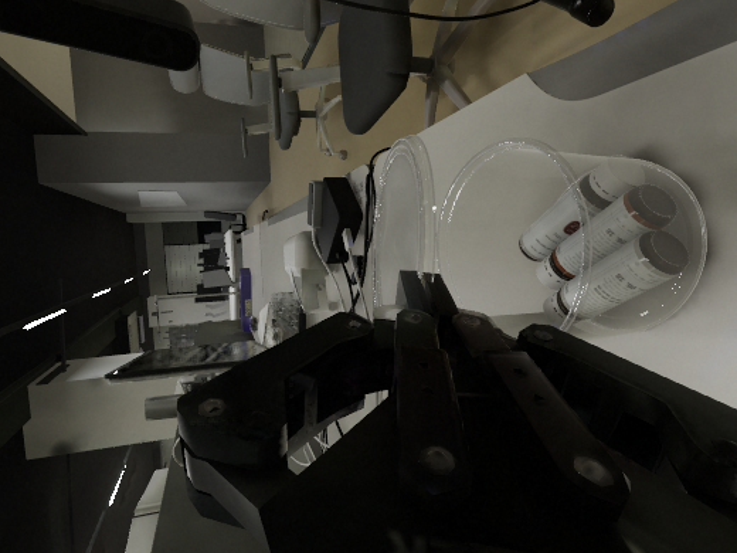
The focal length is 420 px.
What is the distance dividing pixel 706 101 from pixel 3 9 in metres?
0.354

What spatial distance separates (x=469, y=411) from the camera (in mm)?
96

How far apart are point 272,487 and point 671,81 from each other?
258mm

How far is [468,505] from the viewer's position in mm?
71

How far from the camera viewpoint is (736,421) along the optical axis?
0.097m

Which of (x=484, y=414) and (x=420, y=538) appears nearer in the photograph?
(x=420, y=538)

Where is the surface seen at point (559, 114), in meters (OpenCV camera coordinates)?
(0.121, -0.105, 0.288)

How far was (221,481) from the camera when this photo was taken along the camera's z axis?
7.9 cm

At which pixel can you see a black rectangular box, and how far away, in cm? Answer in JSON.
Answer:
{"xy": [335, 192], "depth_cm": 66.7}

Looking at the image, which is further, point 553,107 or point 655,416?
point 553,107

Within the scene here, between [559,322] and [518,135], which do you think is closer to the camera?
[559,322]

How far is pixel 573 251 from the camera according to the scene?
9.83 inches

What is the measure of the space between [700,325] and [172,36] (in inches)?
13.04

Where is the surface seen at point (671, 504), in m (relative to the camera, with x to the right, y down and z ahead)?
(0.053, 0.040, 0.080)

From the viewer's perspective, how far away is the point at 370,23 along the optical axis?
1288 mm

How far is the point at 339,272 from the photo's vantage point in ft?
2.577

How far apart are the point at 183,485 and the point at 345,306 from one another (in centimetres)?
80.6

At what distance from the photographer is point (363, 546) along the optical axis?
0.211 ft
